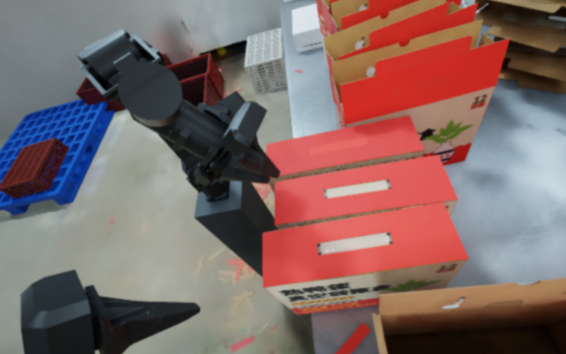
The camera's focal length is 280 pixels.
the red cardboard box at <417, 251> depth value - 37.1 centimeters
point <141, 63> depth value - 27.6 centimeters
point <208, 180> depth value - 44.2 centimeters
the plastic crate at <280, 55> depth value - 215.5 centimeters
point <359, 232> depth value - 40.7 centimeters
